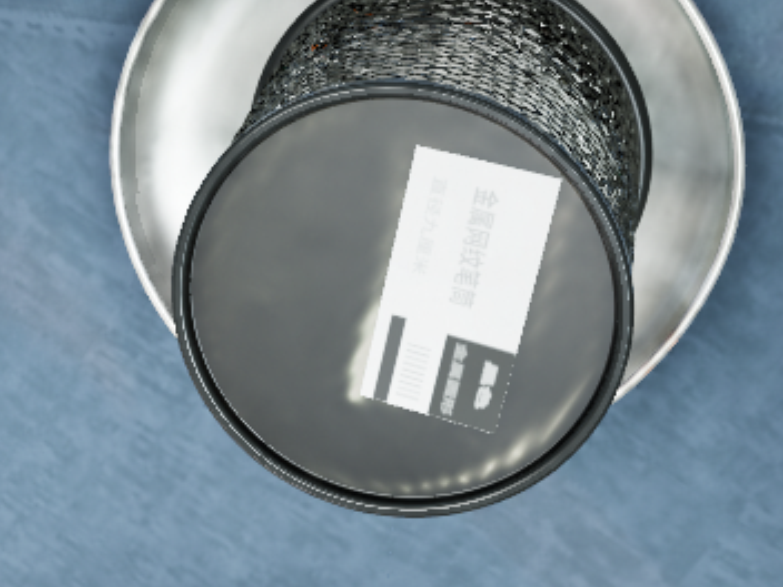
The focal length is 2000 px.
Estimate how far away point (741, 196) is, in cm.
42.1
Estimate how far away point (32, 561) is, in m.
0.498
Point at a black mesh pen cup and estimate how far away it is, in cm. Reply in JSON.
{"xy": [314, 263], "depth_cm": 35.6}
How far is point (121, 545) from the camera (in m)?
0.492
